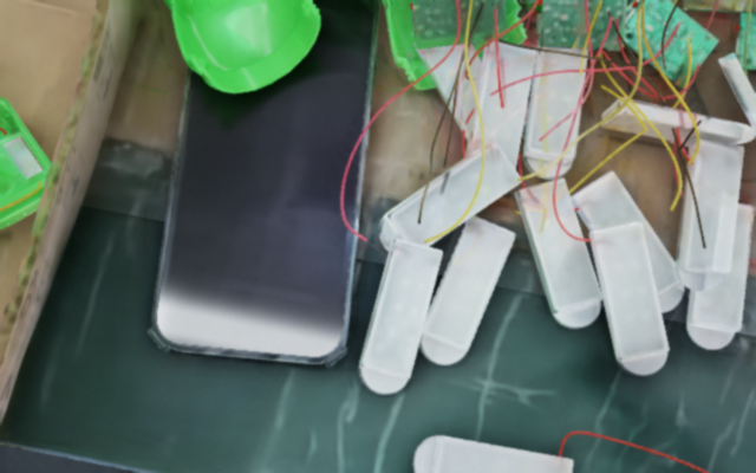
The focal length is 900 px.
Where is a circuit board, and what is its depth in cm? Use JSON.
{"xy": [480, 25], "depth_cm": 35.0}
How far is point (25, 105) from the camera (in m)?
0.350
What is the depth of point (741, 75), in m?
0.353
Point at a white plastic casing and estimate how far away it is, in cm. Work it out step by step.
Pixel: (474, 283)
Edges: (434, 362), (492, 223)
Apparent size = sqrt((492 - 434)**2 + (362 - 223)**2) = 151 px
Physical size ~ 5.9 cm
Distance = focal length * physical size / apparent size = 900 * 5.9 / 151 = 35.2 cm
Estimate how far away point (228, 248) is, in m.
0.343
